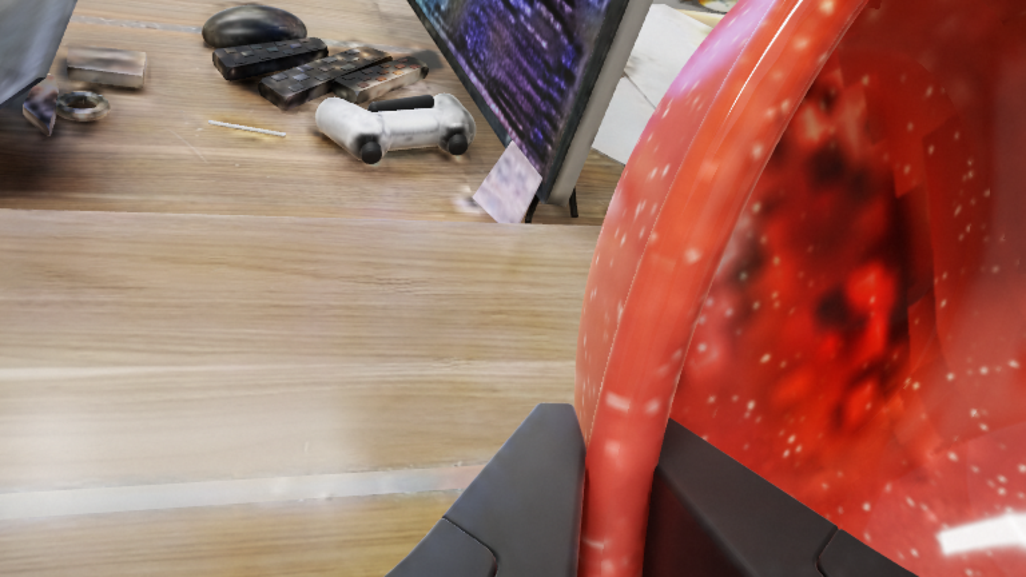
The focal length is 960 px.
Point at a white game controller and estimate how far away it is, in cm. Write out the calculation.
Pixel: (381, 120)
Endpoints: (322, 131), (475, 126)
Span in pixels = √((475 − 322)² + (131 − 126)²) = 153 px
Actual span ≈ 15.4 cm
Distance from the camera = focal length × actual span / span in pixels = 960 × 15.4 / 153 = 96.6 cm
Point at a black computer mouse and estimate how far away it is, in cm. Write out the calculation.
Pixel: (238, 34)
Endpoints: (201, 30), (299, 18)
Span in pixels = √((299 − 201)² + (30 − 18)²) = 99 px
Actual span ≈ 11.2 cm
Distance from the camera = focal length × actual span / span in pixels = 960 × 11.2 / 99 = 108.6 cm
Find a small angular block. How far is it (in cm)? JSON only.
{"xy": [40, 96], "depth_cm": 91.4}
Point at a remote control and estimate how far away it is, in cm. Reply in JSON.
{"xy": [410, 68], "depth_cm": 110.7}
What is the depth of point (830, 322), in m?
0.173
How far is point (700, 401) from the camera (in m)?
0.164
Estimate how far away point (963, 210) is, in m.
0.184
